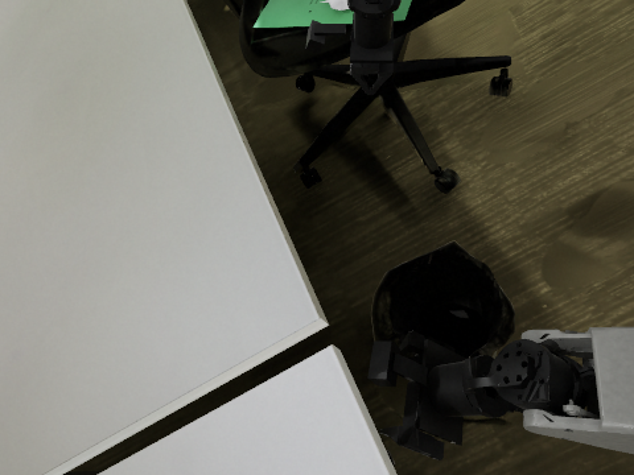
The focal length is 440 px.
What's the camera depth reading for the spot at column 551, row 339? Measure in centimetres. -> Roughly 42.4 centimetres.
The spot at column 348, row 104 vs the spot at column 620, row 400: is the first one nearer the camera? -> No
Please estimate how far the spot at column 311, row 54 lies from the spot at column 620, row 400. Measure in centimetres. -> The distance is about 82.5 centimetres.
Measure the spot at column 551, row 339 to the spot at column 628, row 391, straight line. Measure in centimetres. -> 7.5 centimetres or so.
What's the spatial distance between the spot at column 348, row 104 and the spot at column 425, row 414? Measure in centimetres. -> Around 101.3 centimetres.
Answer this for the image: the spot at column 425, row 414 closer to the camera than the spot at column 311, row 54? -> Yes
